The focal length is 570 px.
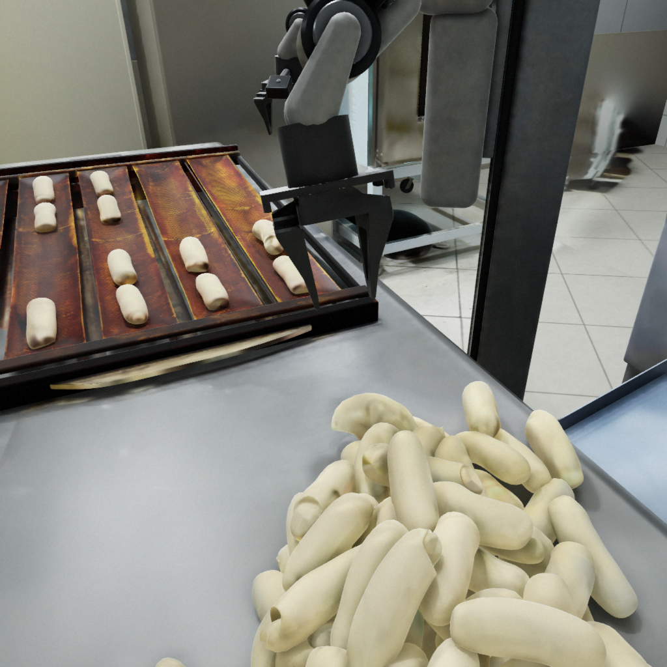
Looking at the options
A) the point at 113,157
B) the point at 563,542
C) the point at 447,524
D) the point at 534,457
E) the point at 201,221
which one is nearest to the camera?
the point at 447,524

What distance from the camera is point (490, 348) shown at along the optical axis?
3.550ft

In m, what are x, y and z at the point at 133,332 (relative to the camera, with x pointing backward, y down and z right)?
(-0.656, -0.001, -0.231)

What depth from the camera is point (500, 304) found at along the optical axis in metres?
1.032

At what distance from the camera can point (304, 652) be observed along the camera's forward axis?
0.325m

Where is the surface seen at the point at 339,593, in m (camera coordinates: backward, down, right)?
(-0.344, 0.157, 0.003)

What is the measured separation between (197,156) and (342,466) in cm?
94.1

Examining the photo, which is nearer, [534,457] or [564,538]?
[564,538]

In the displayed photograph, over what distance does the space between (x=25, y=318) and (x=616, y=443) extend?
27.17 inches

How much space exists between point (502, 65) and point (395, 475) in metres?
0.685

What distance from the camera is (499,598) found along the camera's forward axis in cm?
30.8

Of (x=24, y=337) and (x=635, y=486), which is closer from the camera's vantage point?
(x=635, y=486)

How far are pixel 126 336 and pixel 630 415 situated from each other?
21.87 inches

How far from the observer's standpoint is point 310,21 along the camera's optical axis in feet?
1.293

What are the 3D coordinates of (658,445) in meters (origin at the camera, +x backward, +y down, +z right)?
(-0.551, 0.109, 0.316)

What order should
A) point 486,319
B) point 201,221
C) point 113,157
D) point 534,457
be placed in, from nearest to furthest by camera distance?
point 534,457, point 201,221, point 486,319, point 113,157

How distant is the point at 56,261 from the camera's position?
0.841m

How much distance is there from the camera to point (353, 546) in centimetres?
38.0

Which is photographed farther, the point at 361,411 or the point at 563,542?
the point at 361,411

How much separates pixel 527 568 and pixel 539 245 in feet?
2.287

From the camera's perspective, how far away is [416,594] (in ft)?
1.006

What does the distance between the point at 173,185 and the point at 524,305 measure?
69.5 cm

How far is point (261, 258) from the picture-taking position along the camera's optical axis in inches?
32.98
